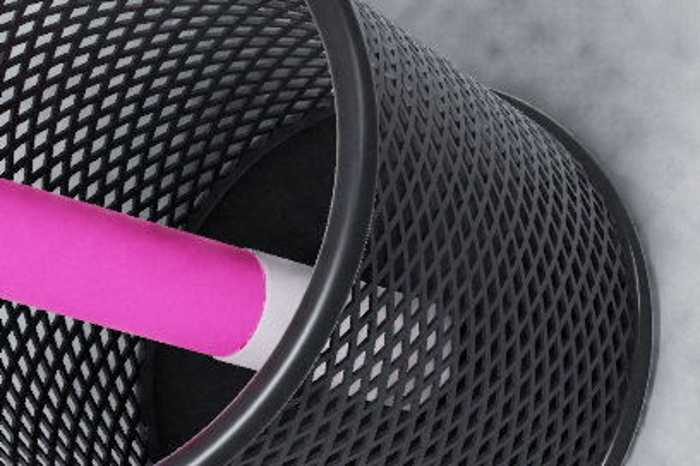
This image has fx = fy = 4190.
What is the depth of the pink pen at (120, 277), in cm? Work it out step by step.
Real span ≈ 1.5 cm
Endpoints: (107, 327), (138, 217)
Span in pixels = √((138 - 107)² + (327 - 217)²) = 114 px
Distance = focal length × real span / span in pixels = 4190 × 1.5 / 114 = 55.1 cm
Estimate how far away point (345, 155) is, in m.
0.513
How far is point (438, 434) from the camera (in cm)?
55.4
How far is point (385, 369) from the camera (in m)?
0.534
